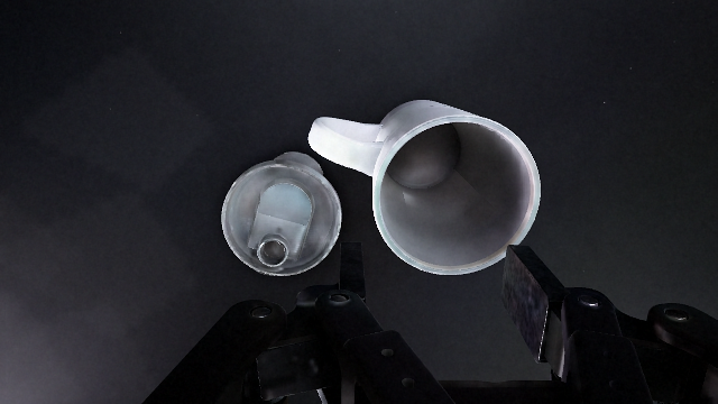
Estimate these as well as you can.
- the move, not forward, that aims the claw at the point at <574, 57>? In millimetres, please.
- right 133 mm, up 59 mm
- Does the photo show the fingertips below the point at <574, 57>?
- yes
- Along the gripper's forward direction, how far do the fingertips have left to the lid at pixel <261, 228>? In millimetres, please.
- 198 mm
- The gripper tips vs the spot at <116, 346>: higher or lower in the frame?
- higher
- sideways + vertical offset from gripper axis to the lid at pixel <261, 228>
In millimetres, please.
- left 93 mm, down 63 mm
